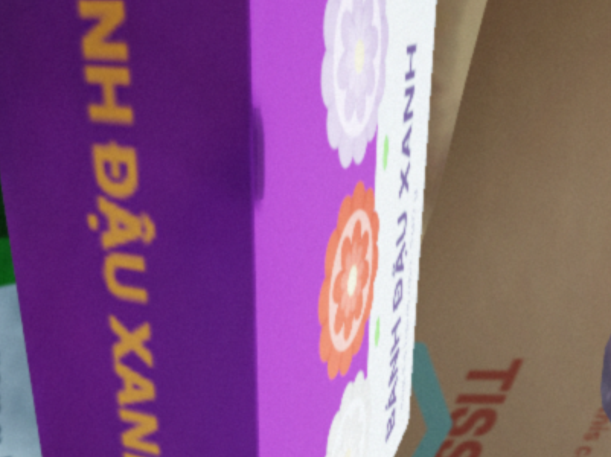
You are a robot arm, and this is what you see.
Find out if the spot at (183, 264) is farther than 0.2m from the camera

No

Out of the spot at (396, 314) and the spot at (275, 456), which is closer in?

The spot at (275, 456)

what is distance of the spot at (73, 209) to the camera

0.120m

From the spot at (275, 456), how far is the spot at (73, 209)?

0.059m

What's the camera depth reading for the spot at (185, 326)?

0.118m

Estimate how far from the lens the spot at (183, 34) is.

0.102m

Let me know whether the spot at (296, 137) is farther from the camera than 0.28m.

No

